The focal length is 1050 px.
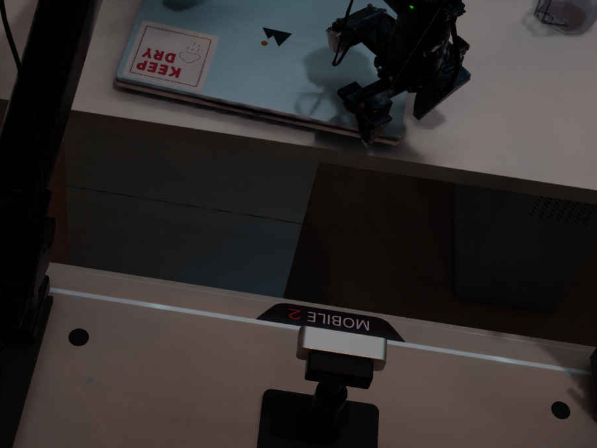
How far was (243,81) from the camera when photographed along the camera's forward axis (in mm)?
1175

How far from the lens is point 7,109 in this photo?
2.956 feet

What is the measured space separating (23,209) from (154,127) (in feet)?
0.975

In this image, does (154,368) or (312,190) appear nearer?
(154,368)

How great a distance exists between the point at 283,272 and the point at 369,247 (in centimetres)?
37.0

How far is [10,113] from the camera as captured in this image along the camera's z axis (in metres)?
0.898

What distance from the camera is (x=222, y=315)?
3.347 feet

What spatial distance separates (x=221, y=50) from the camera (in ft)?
3.932

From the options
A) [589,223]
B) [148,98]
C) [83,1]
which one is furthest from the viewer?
[589,223]

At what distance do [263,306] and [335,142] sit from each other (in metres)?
0.232

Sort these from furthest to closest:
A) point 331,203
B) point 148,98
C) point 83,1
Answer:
point 331,203, point 148,98, point 83,1

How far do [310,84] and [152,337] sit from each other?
0.363 m

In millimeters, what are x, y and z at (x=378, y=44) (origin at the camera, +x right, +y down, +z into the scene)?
(84, -188, 1099)

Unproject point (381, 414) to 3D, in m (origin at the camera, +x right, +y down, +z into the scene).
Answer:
(0.078, 0.179, 0.983)

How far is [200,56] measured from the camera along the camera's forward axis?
1.188 meters

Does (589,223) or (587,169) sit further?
(589,223)

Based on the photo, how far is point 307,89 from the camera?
118.2 cm

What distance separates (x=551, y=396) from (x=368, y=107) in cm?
34.4

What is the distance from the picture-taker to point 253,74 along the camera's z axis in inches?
46.59

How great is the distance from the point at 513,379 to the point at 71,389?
42.4cm

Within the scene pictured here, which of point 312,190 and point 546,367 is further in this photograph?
point 312,190

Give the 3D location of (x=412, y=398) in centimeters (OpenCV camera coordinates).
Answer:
(10.8, 16.6, 99.7)

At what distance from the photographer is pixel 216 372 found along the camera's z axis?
983 millimetres
